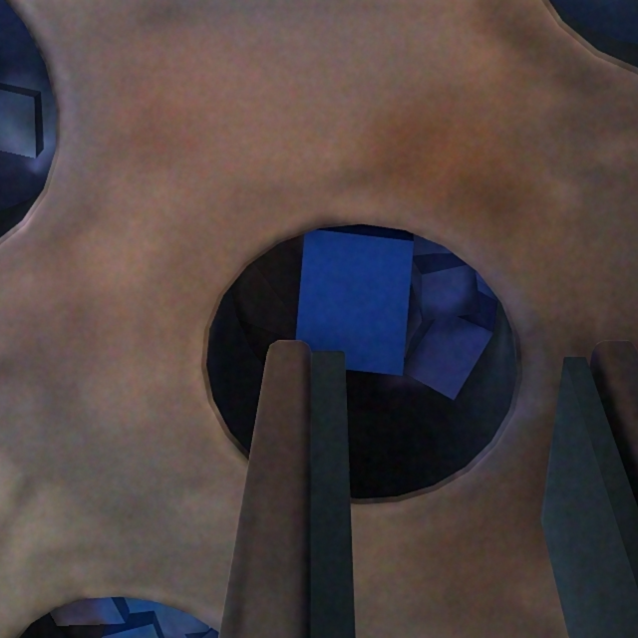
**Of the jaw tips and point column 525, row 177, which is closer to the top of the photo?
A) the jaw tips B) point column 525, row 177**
B

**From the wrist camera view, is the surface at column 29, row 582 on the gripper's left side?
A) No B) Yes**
B

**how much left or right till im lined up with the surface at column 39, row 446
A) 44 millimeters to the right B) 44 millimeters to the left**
B

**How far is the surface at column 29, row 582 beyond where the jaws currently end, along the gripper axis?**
12 millimeters

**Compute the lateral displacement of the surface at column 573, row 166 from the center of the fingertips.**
12 millimeters to the right

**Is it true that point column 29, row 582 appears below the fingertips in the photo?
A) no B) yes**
B

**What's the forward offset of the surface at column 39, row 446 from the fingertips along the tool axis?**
14 millimeters

